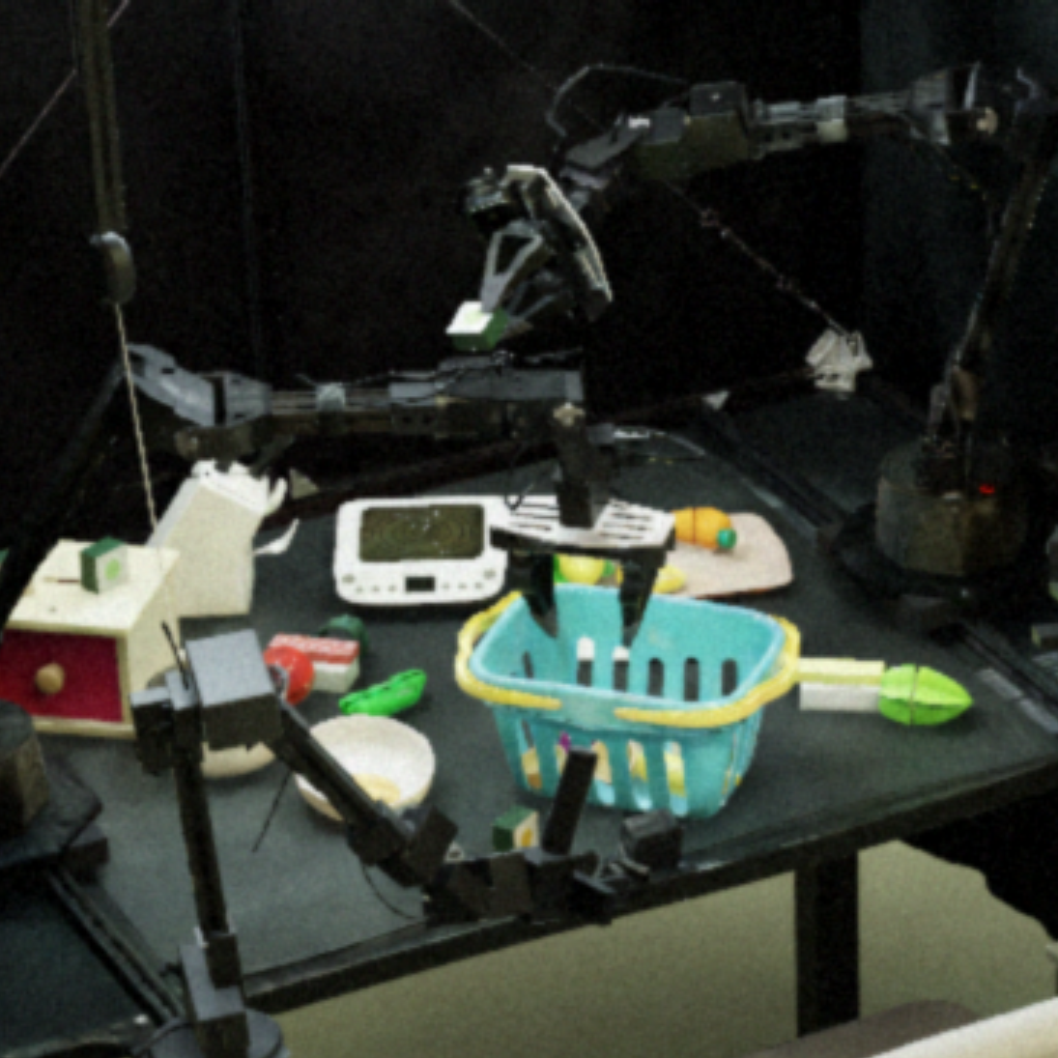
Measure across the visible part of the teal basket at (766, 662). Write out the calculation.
True size ~ 25.6 cm
Opposite edges: (455, 674), (761, 718)
Apparent size = sqrt((761 - 455)**2 + (718 - 674)**2) = 309 px
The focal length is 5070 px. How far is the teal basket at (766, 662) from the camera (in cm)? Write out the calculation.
Depth = focal length * true size / apparent size = 5070 * 25.6 / 309 = 420.0 cm
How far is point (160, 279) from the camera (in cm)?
454.4
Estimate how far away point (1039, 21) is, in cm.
448.6
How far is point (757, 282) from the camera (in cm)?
485.5
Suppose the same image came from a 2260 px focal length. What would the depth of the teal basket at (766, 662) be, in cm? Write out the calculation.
Depth = focal length * true size / apparent size = 2260 * 25.6 / 309 = 187.2 cm
